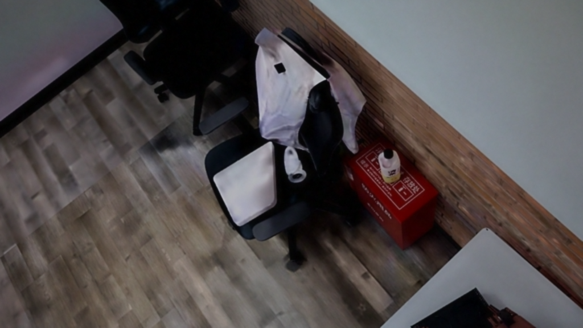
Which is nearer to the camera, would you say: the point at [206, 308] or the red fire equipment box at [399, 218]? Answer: red fire equipment box at [399, 218]
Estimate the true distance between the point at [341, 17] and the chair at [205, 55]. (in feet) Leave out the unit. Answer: 5.0
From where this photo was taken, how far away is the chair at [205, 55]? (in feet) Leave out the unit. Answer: 8.9
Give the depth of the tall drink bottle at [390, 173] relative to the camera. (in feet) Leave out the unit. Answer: 6.7
